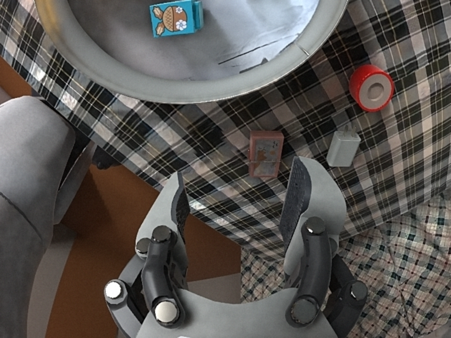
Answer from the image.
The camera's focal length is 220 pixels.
**the white usb charger at (345, 146) or the red cylinder at (372, 83) nearer to camera**
red cylinder

**Estimate the camera's range to the pink case at (261, 141). In millimetres, please. Leave out the unit.**
275

**How wide does the hand have to open to take the pink case at (261, 141) (millimetres)? Leave out the unit.**
45

